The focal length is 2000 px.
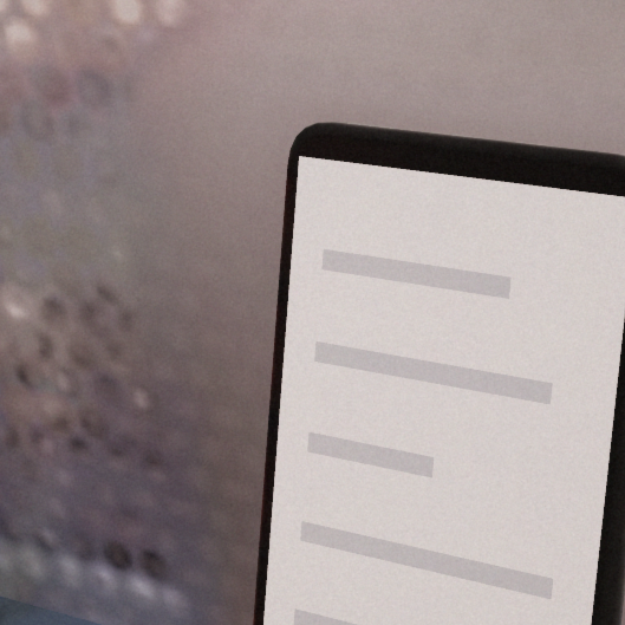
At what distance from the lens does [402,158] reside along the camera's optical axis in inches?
14.74

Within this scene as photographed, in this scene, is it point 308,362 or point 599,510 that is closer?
point 599,510

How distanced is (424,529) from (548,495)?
2.7 centimetres

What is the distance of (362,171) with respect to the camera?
378 millimetres

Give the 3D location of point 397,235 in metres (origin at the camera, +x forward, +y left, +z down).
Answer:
(0.376, -0.016, -0.014)

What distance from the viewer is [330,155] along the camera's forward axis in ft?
1.252

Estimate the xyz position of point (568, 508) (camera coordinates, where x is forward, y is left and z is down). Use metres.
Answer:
(0.365, -0.047, 0.036)

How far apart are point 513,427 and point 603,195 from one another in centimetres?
4.6

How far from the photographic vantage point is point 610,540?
1.190 ft

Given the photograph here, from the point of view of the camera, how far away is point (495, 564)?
374 mm

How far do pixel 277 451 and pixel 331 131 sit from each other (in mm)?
64

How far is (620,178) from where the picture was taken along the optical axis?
0.354 m

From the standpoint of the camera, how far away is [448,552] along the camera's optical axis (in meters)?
0.378

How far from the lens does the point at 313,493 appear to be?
391 millimetres

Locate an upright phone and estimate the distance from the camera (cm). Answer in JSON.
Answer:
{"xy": [454, 403], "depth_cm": 37.4}

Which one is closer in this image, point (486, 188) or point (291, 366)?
point (486, 188)

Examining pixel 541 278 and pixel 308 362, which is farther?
pixel 308 362

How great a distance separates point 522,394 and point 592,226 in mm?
34
